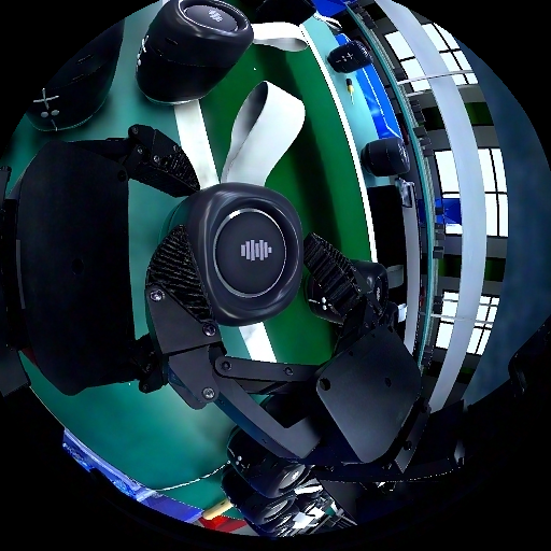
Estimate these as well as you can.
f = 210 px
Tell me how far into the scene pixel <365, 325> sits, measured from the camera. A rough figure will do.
About 5 in
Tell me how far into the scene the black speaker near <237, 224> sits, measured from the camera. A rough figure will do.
About 5 in
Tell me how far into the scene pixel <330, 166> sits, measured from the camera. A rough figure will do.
About 17 in
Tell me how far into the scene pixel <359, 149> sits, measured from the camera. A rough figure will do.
About 21 in
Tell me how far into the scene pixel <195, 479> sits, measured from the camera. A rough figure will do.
About 10 in
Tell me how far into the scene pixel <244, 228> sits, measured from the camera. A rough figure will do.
About 5 in
